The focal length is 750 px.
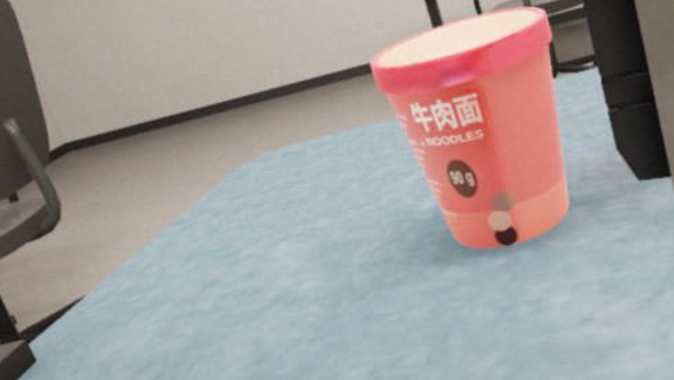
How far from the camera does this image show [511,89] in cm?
40.2

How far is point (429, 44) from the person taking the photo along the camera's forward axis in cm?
44.4

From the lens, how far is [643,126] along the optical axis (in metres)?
0.092

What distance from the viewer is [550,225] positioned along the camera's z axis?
443mm

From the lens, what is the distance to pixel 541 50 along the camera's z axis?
41.1 cm

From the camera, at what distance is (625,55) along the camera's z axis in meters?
0.089

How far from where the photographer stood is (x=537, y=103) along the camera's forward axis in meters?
0.414
